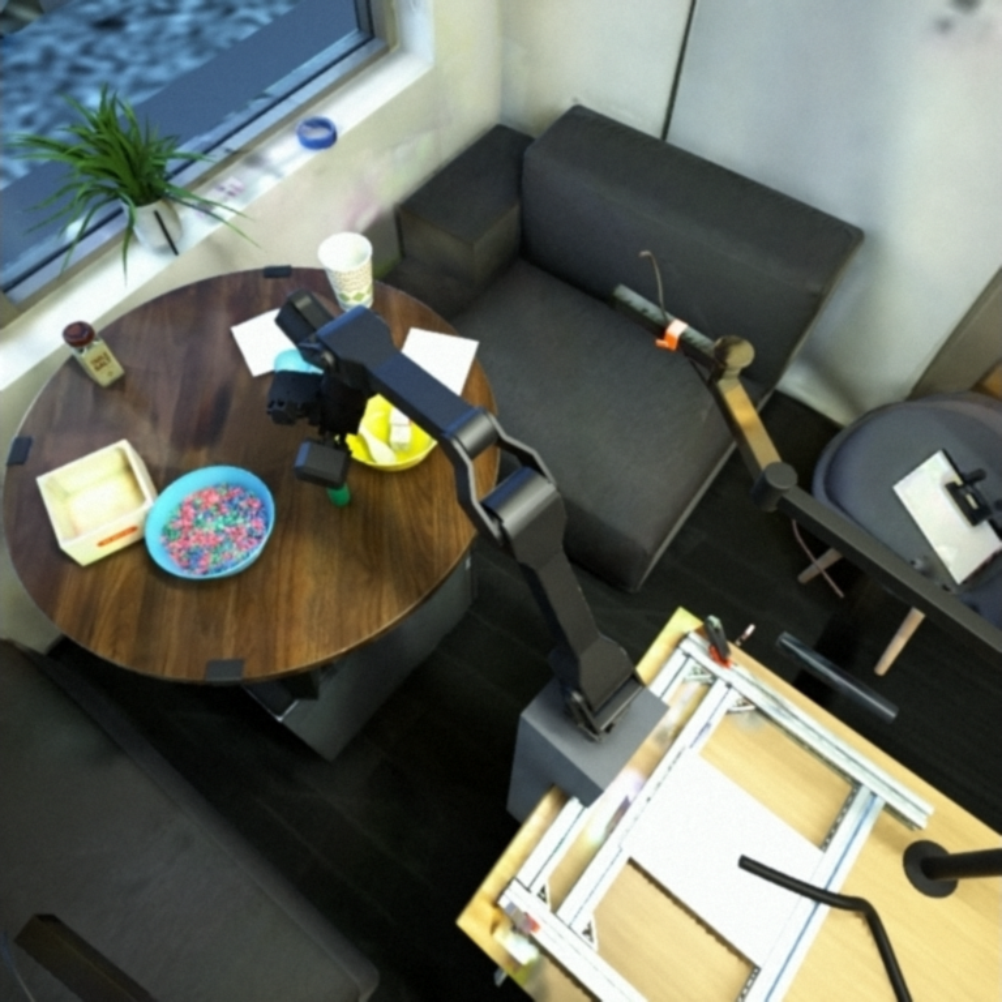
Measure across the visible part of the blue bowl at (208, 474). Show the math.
True span ≈ 17.0 cm
Edges: (146, 522), (272, 522)
Apparent span = 272 - 146 = 126 px
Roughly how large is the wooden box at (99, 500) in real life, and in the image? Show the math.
True span ≈ 14.5 cm
Edges: (81, 458), (120, 547)
Apparent span = √((120 - 81)² + (547 - 458)²) = 97 px
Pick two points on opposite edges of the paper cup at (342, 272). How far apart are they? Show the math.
True span ≈ 7.4 cm
Edges: (326, 273), (371, 271)
Apparent span = √((371 - 326)² + (273 - 271)²) = 45 px
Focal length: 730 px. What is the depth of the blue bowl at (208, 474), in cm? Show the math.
Depth = focal length · true span / apparent span = 730 · 17.0 / 126 = 98.5 cm
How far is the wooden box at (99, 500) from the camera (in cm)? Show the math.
Depth = focal length · true span / apparent span = 730 · 14.5 / 97 = 109.1 cm
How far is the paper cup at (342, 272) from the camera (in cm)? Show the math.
Depth = focal length · true span / apparent span = 730 · 7.4 / 45 = 120.0 cm
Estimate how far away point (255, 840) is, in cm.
180.9
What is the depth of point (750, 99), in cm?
185.1
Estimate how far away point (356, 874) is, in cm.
177.8
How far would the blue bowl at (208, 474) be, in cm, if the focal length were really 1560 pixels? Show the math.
Depth = focal length · true span / apparent span = 1560 · 17.0 / 126 = 210.5 cm
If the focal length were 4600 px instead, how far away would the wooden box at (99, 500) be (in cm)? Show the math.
Depth = focal length · true span / apparent span = 4600 · 14.5 / 97 = 687.6 cm
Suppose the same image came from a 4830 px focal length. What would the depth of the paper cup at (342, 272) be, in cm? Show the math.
Depth = focal length · true span / apparent span = 4830 · 7.4 / 45 = 794.3 cm
